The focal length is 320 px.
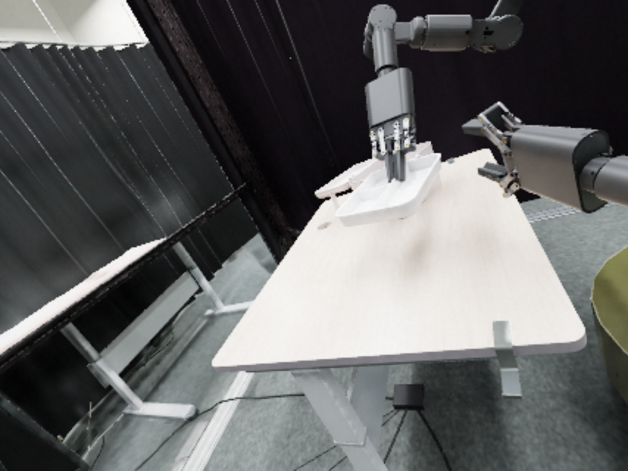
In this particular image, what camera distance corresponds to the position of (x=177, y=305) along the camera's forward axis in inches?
80.26

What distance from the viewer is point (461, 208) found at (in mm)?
730

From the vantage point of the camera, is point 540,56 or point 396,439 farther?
point 540,56

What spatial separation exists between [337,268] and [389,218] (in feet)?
0.82

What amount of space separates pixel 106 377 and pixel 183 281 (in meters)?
0.70

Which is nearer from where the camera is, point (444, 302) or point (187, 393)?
point (444, 302)

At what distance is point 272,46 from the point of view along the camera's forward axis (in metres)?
1.98

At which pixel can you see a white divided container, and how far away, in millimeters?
(393, 195), 608 millimeters

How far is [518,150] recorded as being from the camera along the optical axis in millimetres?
404

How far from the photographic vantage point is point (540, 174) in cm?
39.1

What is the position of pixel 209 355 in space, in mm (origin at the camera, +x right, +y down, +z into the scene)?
(-601, 692, 1858)

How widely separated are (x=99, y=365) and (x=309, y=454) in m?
1.08

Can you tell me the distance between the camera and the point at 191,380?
171.9 cm

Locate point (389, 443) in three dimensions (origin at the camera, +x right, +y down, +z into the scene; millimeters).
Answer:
(231, 637, 974)

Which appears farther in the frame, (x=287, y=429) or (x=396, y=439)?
(x=287, y=429)

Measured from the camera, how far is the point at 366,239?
0.81 metres

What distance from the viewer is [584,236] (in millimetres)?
1362

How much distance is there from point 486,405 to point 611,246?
0.87 metres
